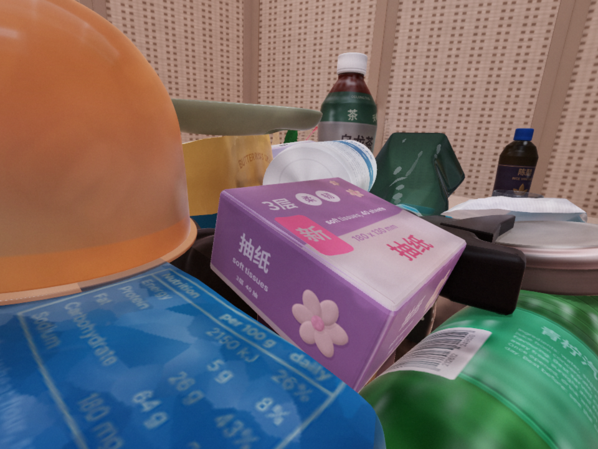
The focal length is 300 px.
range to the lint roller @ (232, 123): 11 cm
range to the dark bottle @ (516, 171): 56 cm
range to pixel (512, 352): 9 cm
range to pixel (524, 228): 16 cm
